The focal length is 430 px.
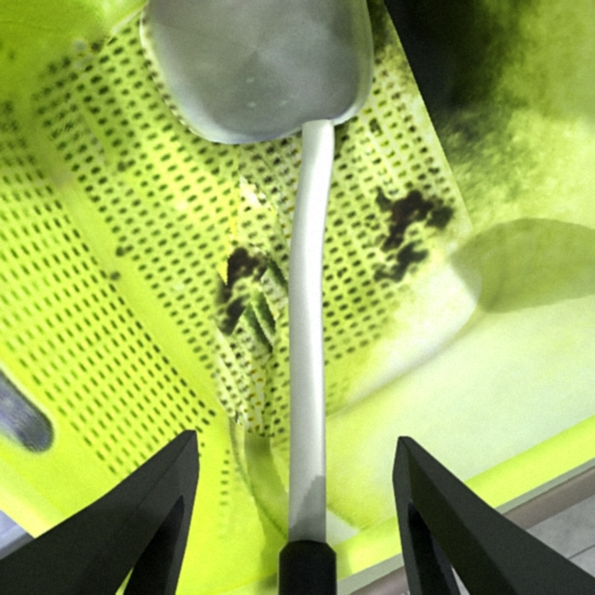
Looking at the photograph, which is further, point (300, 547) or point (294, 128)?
point (294, 128)

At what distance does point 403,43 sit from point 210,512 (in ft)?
0.78

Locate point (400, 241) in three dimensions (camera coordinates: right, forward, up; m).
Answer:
(0.052, 0.217, 0.029)

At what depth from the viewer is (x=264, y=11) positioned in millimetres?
194

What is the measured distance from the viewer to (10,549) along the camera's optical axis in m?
0.26

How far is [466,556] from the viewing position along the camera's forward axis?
0.215ft

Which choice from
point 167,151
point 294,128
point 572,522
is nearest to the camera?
point 294,128

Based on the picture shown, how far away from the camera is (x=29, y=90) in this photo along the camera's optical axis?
0.20 metres

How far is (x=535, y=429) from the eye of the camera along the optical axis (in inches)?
5.79

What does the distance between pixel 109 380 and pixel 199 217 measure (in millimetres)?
89

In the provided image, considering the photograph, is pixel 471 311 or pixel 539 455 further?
pixel 471 311

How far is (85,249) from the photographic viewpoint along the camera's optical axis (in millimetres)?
214

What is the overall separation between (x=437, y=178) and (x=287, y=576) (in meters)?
0.18

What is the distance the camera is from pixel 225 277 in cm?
22.2

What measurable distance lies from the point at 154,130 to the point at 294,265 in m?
0.10

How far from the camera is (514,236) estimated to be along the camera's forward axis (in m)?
0.21

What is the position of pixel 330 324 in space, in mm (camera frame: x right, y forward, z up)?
(17, 226, -15)
